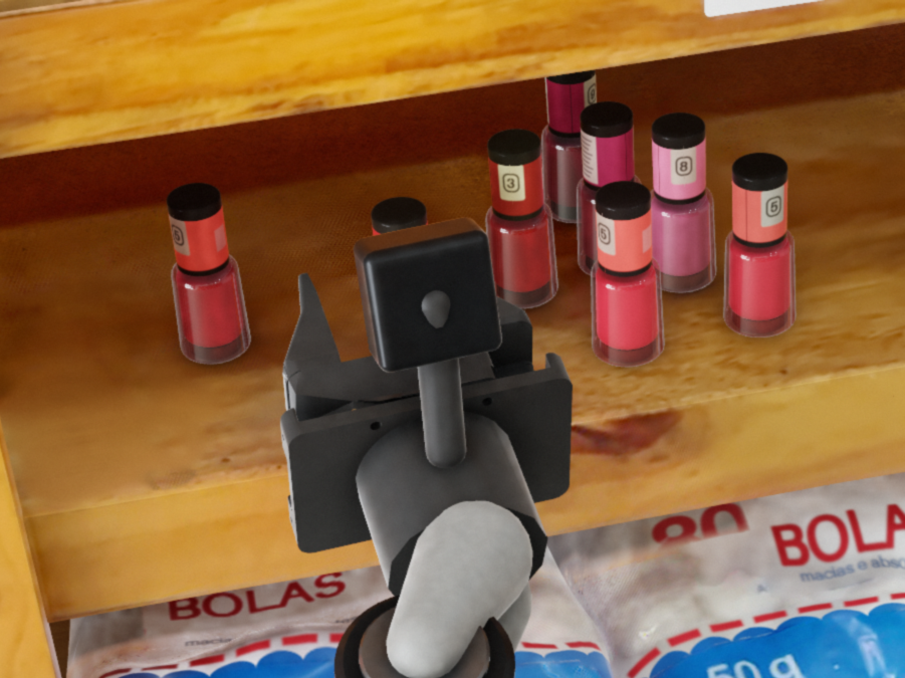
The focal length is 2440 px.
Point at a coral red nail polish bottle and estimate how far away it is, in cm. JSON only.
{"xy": [637, 298], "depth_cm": 97.1}
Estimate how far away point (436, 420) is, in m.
0.816
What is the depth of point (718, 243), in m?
1.062
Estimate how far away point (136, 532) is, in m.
0.954
